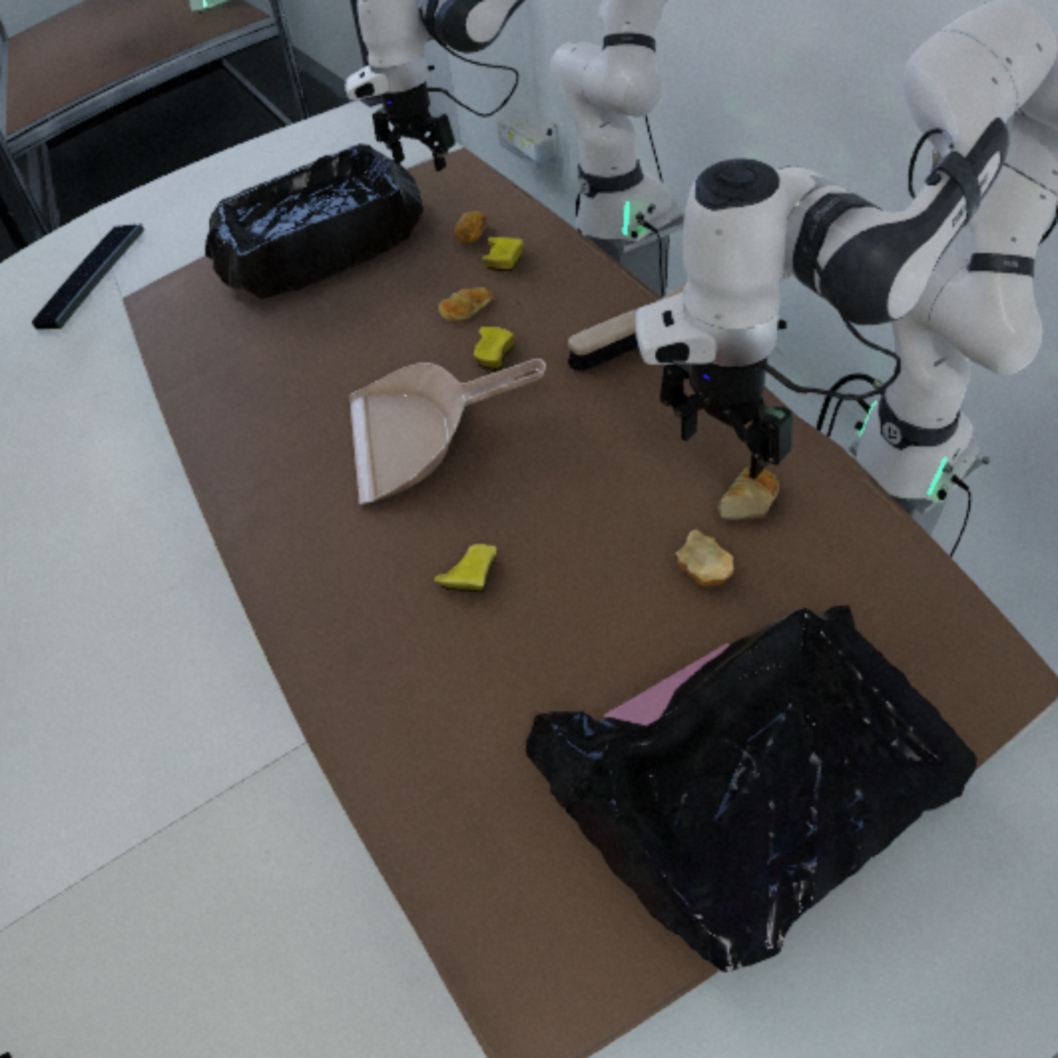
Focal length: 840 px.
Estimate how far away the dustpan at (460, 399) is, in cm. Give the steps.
True span ~ 29.7 cm
Edge pixels: (354, 453), (541, 359)
Span in pixels = sqrt((541 - 354)**2 + (453 - 359)**2) = 209 px
Depth = focal length * true span / span in pixels = 840 * 29.7 / 209 = 119.4 cm
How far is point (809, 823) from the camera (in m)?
0.783
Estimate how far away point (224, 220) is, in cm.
132.2
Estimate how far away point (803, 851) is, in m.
0.759
